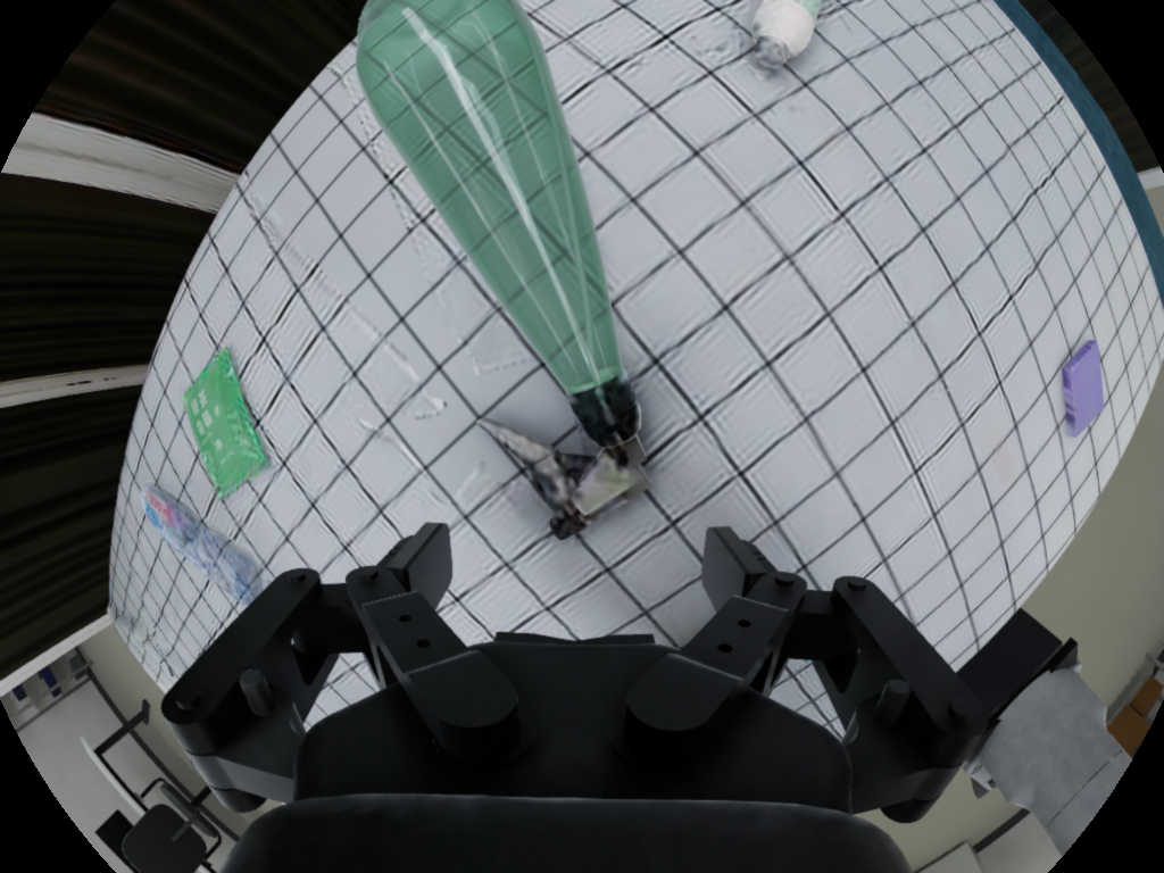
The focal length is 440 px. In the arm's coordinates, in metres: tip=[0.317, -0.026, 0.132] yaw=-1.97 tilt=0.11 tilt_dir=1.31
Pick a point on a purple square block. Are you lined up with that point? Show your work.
Purple square block: pixel (1077, 374)
Where the gripper would land: (596, 481)
Offset right in the picture ≈ 0.367 m
Offset up in the picture ≈ 0.082 m
Picture right, in the arm's axes = (cos(yaw), sin(yaw)) = (cos(-1.97), sin(-1.97)) = (-0.389, -0.921)
Picture up, in the arm's axes = (-sin(yaw), cos(yaw)) = (0.921, -0.389)
Move = offset right × picture right + offset up × picture up = 0.367 × (-0.389, -0.921) + 0.082 × (0.921, -0.389) = (-0.067, -0.370) m
New position = tip + move = (0.317, -0.026) + (-0.067, -0.370) = (0.250, -0.396) m
Distance to move = √((-0.067)² + (-0.370)²) = 0.376 m
Lined up (within 0.02 m)? 0.376 ≥ 0.02, so no
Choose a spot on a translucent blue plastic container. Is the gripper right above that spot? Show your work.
Translucent blue plastic container: pixel (227, 576)
Where the gripper would land: (596, 481)
Offset right in the picture ≈ -0.317 m
Offset up in the picture ≈ -0.113 m
Picture right, in the arm's axes = (cos(yaw), sin(yaw)) = (cos(-1.97), sin(-1.97)) = (-0.389, -0.921)
Picture up, in the arm's axes = (-sin(yaw), cos(yaw)) = (0.921, -0.389)
Move = offset right × picture right + offset up × picture up = -0.317 × (-0.389, -0.921) + (-0.113) × (0.921, -0.389) = (0.019, 0.336) m
New position = tip + move = (0.317, -0.026) + (0.019, 0.336) = (0.336, 0.310) m
Distance to move = √(0.019² + 0.336²) = 0.337 m
Lined up (within 0.02 m)? 0.337 ≥ 0.02, so no
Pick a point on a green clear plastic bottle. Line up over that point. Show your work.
Green clear plastic bottle: pixel (491, 157)
Where the gripper would land: (596, 481)
Offset right in the picture ≈ -0.040 m
Offset up in the picture ≈ 0.146 m
Picture right, in the arm's axes = (cos(yaw), sin(yaw)) = (cos(-1.97), sin(-1.97)) = (-0.389, -0.921)
Picture up, in the arm's axes = (-sin(yaw), cos(yaw)) = (0.921, -0.389)
Move = offset right × picture right + offset up × picture up = -0.040 × (-0.389, -0.921) + 0.146 × (0.921, -0.389) = (0.150, -0.020) m
New position = tip + move = (0.317, -0.026) + (0.150, -0.020) = (0.467, -0.046) m
Distance to move = √(0.150² + (-0.020)²) = 0.151 m
Already lined up (within 0.02 m)? 0.151 ≥ 0.02, so no
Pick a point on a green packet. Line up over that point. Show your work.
Green packet: pixel (211, 427)
Where the gripper would land: (596, 481)
Offset right in the picture ≈ -0.310 m
Offset up in the picture ≈ 0.017 m
Picture right, in the arm's axes = (cos(yaw), sin(yaw)) = (cos(-1.97), sin(-1.97)) = (-0.389, -0.921)
Picture up, in the arm's axes = (-sin(yaw), cos(yaw)) = (0.921, -0.389)
Move = offset right × picture right + offset up × picture up = -0.310 × (-0.389, -0.921) + 0.017 × (0.921, -0.389) = (0.136, 0.279) m
New position = tip + move = (0.317, -0.026) + (0.136, 0.279) = (0.453, 0.253) m
Distance to move = √(0.136² + 0.279²) = 0.310 m
Already lined up (within 0.02 m)? 0.310 ≥ 0.02, so no
